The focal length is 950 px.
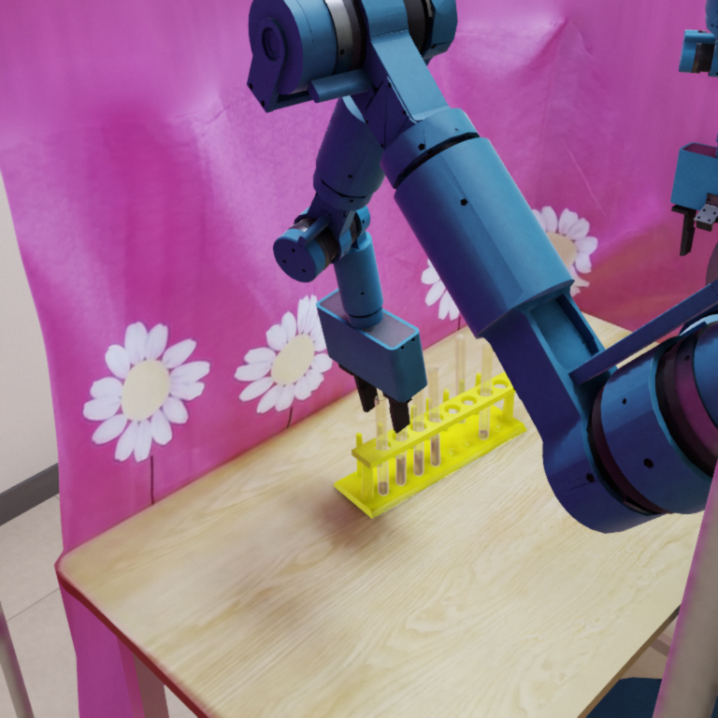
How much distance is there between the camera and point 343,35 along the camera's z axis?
2.226 feet

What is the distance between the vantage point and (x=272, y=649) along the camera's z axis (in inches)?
42.13

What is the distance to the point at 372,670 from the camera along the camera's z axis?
104.4cm

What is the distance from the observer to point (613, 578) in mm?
1160

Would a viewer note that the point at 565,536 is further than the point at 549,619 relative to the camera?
Yes

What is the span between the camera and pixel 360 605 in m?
1.12

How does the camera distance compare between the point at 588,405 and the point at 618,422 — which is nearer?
the point at 618,422

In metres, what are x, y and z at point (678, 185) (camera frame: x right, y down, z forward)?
(0.474, -0.257, 1.408)

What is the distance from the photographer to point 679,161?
4.569 ft

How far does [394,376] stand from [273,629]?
324 millimetres

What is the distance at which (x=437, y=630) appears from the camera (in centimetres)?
109.2

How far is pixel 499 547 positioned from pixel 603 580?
0.13 meters

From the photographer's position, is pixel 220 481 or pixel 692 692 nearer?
pixel 692 692

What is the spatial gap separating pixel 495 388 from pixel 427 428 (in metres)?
0.14

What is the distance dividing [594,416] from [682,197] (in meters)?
0.90

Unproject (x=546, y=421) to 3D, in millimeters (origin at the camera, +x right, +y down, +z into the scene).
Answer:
(130, 43, 660)

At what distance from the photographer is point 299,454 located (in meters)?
1.37

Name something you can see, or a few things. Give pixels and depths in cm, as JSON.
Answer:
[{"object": "tall clear test tube", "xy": [483, 391], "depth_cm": 134.3}]
